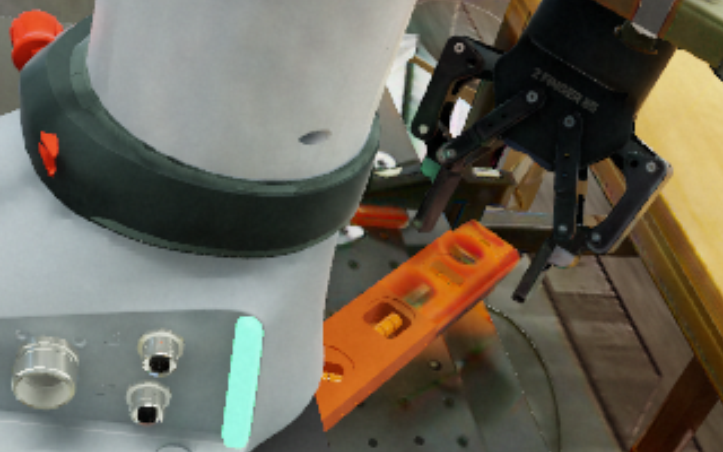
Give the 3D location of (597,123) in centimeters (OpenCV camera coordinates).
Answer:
(12.4, -5.4, 63.9)

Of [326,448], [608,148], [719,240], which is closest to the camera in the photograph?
[326,448]

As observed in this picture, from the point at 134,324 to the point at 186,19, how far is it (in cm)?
12.6

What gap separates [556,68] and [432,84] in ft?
0.225

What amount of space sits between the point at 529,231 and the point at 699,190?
1.621 feet

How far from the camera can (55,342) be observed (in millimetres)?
466

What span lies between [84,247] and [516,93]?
28.2 cm

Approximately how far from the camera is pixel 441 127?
681 mm

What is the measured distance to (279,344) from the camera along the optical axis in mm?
495

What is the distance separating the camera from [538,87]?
65.1 centimetres

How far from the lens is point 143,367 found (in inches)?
18.37

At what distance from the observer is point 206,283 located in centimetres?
46.5

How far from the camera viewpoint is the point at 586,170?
664mm

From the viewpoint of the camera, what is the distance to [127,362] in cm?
48.1

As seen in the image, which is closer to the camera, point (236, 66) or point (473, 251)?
point (236, 66)

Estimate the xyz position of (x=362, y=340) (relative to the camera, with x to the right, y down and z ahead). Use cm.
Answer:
(0.1, 5.9, 63.0)
